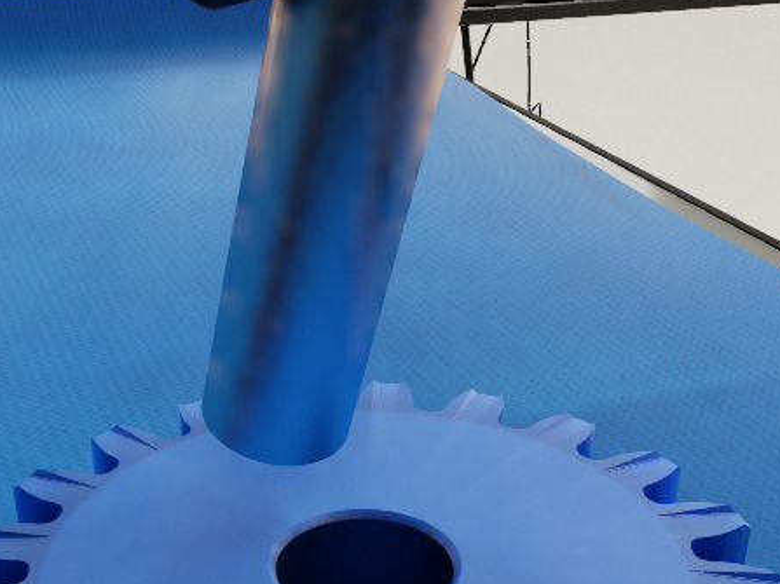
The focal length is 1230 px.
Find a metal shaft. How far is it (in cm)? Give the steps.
Location: (278, 332)
Endpoints: (244, 164), (408, 208)
Span in pixels = sqrt((408 - 244)**2 + (208 - 164)**2) = 170 px
True span ~ 1.2 cm
Distance = focal length * true span / span in pixels = 1230 * 1.2 / 170 = 8.7 cm
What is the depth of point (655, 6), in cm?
55.3
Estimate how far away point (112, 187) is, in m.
0.330
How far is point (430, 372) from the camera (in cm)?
23.1
